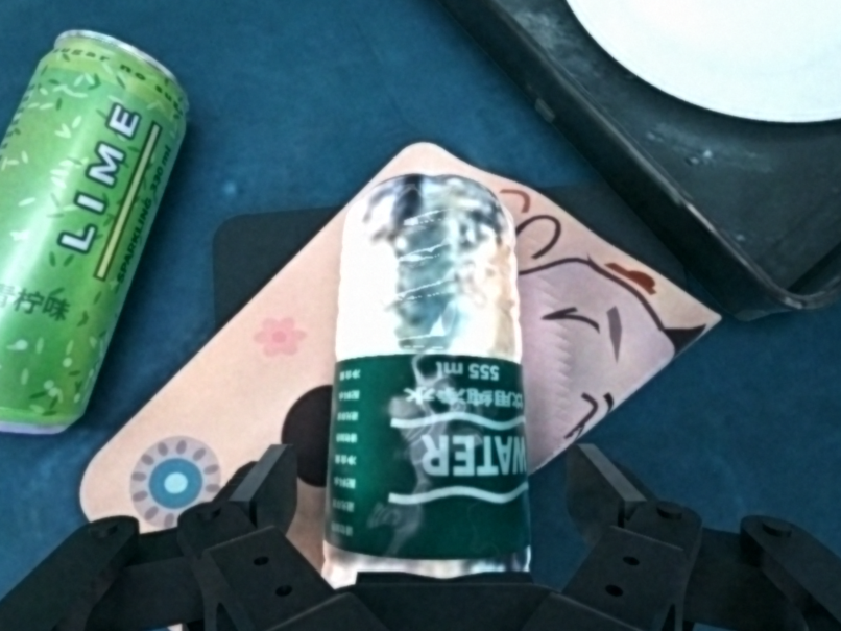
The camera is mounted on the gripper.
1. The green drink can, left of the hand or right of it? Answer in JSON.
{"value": "left"}
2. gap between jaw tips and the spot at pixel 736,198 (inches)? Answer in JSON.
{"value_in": 7.4}
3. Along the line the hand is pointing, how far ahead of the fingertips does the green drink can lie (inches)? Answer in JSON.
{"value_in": 0.6}
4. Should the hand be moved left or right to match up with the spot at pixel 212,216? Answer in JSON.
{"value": "left"}
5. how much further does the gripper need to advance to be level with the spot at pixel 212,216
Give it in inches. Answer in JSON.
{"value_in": 3.1}
